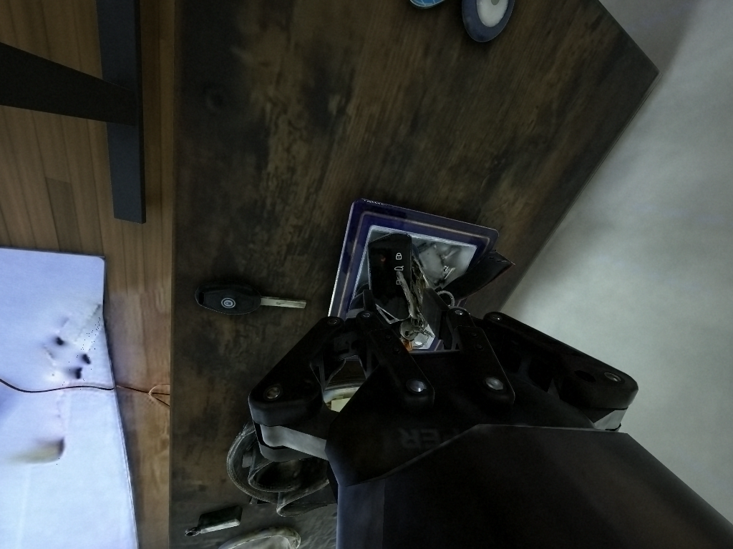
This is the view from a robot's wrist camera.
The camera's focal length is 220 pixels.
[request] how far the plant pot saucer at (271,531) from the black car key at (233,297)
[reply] about 0.528 m
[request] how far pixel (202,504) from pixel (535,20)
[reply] about 0.676 m
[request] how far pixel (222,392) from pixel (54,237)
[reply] about 1.049 m
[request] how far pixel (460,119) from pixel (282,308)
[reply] about 0.225 m
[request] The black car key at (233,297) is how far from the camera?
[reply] about 0.189 m
